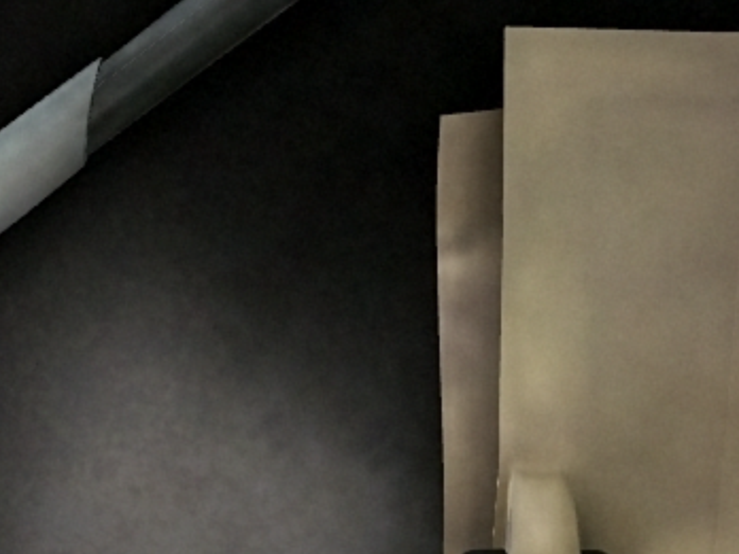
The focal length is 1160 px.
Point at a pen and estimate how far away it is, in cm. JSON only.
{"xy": [62, 115], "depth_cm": 15.3}
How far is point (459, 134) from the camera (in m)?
0.156
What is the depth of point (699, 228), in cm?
16.0
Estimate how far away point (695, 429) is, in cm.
16.6
